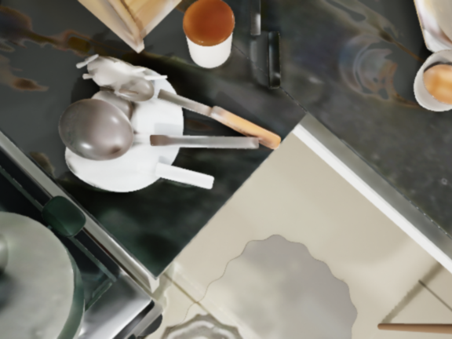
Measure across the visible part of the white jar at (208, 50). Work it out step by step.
Real size ~ 5.8 cm
Edges: (190, 52), (230, 49)
Size in the image = sqrt((230 - 190)**2 + (52 - 49)**2) = 40 px
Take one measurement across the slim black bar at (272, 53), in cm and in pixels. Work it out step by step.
Real size ~ 8.7 cm
Edges: (272, 31), (274, 88)
Size in the image = sqrt((274 - 272)**2 + (88 - 31)**2) = 57 px
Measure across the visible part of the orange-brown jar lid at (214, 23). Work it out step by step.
Real size ~ 6.9 cm
Edges: (183, 23), (234, 23)
Size in the image = 234 - 183 = 51 px
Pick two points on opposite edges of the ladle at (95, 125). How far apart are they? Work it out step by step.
Real size ~ 9.5 cm
Edges: (59, 125), (131, 125)
Size in the image = 131 - 59 = 72 px
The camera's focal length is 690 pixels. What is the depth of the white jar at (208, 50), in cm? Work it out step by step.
Distance from the camera = focal length * real size / size in the image = 690 * 5.8 / 40 = 100.0 cm
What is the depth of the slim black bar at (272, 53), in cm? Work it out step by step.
Distance from the camera = focal length * real size / size in the image = 690 * 8.7 / 57 = 105.3 cm
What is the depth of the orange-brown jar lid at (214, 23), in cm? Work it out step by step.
Distance from the camera = focal length * real size / size in the image = 690 * 6.9 / 51 = 93.4 cm
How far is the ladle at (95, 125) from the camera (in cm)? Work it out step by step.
Distance from the camera = focal length * real size / size in the image = 690 * 9.5 / 72 = 91.0 cm
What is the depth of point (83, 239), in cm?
99.6
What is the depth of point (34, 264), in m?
0.854
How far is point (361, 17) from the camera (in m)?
1.049
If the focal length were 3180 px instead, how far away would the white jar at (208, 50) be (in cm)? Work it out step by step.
Distance from the camera = focal length * real size / size in the image = 3180 * 5.8 / 40 = 461.1 cm
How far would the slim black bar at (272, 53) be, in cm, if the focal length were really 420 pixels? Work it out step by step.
Distance from the camera = focal length * real size / size in the image = 420 * 8.7 / 57 = 64.1 cm
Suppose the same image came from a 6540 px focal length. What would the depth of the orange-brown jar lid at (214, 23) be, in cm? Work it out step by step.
Distance from the camera = focal length * real size / size in the image = 6540 * 6.9 / 51 = 884.8 cm
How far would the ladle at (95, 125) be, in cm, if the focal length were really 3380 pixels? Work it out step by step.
Distance from the camera = focal length * real size / size in the image = 3380 * 9.5 / 72 = 446.0 cm
